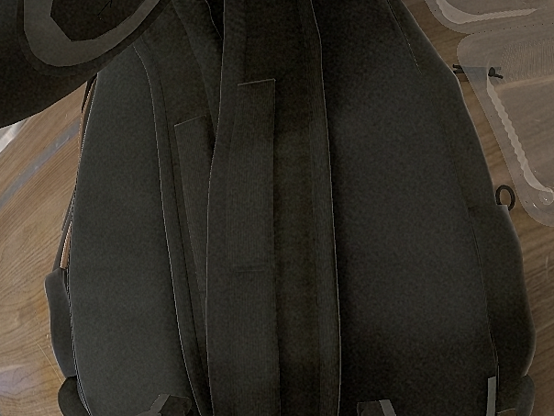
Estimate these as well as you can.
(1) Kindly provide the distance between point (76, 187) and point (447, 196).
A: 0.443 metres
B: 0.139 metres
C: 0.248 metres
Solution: C
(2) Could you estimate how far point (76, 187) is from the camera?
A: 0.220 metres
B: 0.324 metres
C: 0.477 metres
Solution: A
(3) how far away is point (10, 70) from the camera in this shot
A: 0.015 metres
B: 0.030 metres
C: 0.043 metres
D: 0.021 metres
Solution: C
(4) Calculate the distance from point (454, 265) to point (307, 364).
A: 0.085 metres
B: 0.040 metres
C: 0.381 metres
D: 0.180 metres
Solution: A
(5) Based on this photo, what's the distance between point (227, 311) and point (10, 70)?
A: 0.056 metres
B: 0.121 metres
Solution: B
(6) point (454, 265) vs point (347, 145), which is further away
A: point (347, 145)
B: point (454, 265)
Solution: A
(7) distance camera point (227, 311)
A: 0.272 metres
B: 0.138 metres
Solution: B
